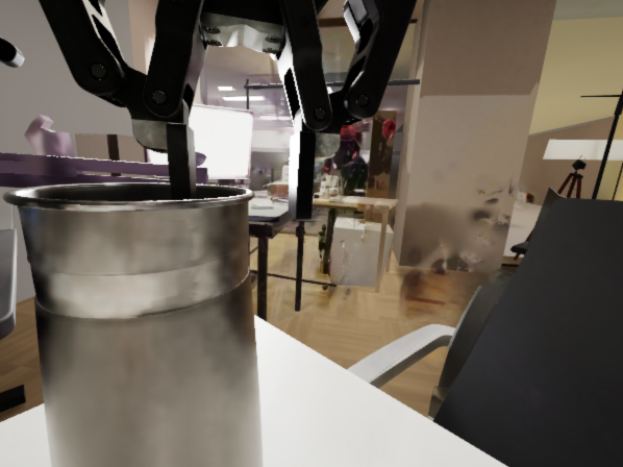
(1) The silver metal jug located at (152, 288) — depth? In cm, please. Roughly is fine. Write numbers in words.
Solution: nine centimetres
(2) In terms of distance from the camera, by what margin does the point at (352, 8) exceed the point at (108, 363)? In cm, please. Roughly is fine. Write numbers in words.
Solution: four centimetres
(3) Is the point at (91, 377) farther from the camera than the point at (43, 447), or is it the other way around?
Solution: the point at (43, 447)
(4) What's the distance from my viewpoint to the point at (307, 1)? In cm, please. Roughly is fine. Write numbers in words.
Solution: ten centimetres
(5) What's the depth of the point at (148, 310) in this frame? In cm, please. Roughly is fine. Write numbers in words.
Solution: nine centimetres
